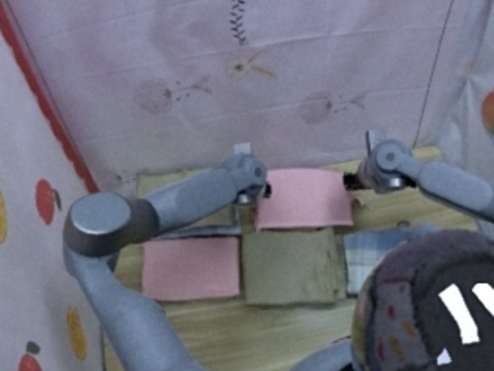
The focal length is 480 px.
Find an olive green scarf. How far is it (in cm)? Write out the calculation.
Position in the image: (305, 257)
Endpoints: (242, 267), (345, 265)
Span in the image = √((345 − 242)² + (267 − 265)²) = 103 px
True span ≈ 25.6 cm
Distance from the camera = focal length × true span ÷ span in the image = 480 × 25.6 ÷ 103 = 119.3 cm
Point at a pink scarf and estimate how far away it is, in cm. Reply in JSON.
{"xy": [213, 277], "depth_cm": 113.8}
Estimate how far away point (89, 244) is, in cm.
63.0
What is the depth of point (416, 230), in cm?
119.0
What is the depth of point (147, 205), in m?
0.749
